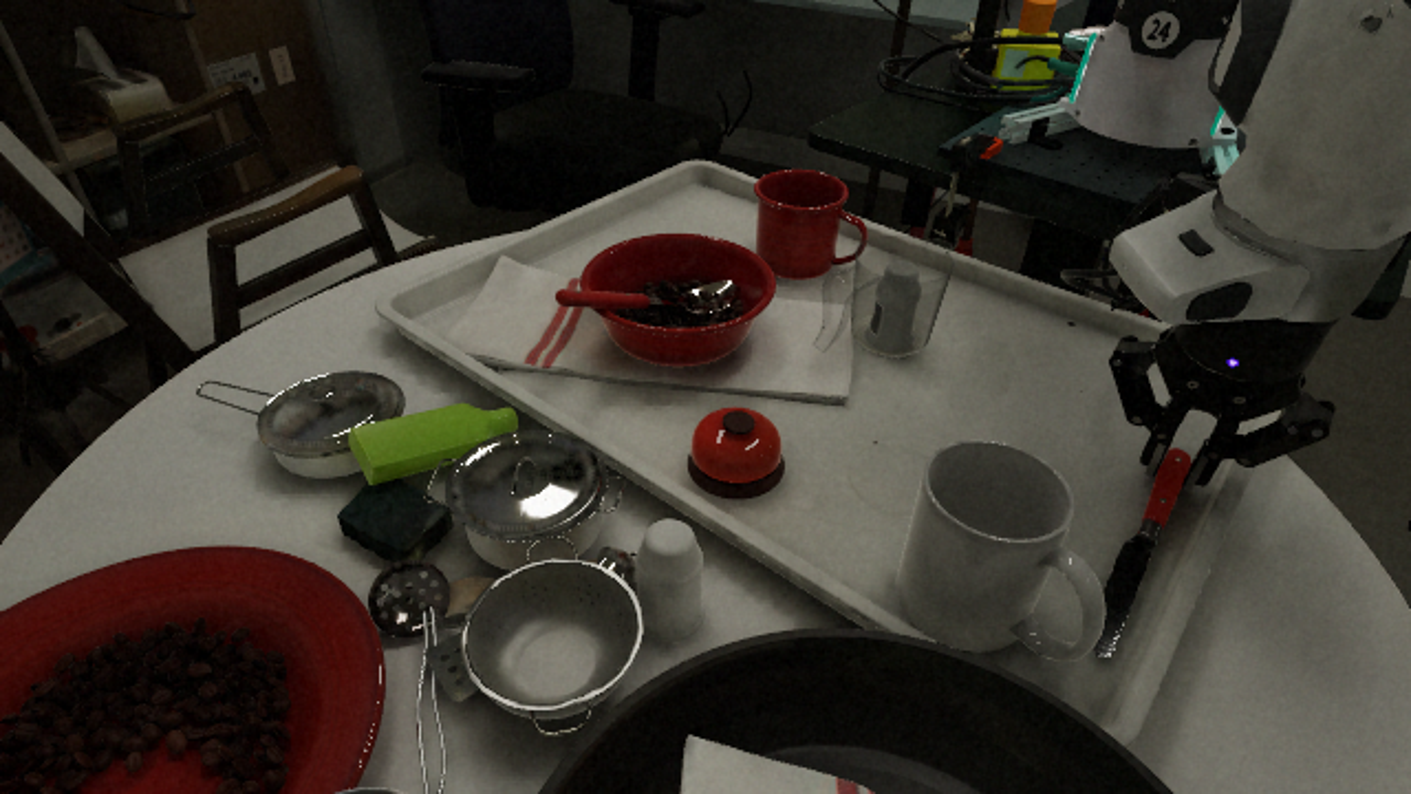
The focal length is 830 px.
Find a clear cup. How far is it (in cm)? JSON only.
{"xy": [916, 305], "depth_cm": 66.8}
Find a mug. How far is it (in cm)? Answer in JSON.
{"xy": [986, 512], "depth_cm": 51.4}
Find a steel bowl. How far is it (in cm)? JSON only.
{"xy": [550, 669], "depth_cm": 46.3}
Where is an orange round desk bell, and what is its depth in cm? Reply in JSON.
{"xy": [750, 459], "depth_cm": 56.2}
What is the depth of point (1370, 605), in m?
0.523
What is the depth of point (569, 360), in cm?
69.0
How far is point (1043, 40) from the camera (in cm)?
99.4
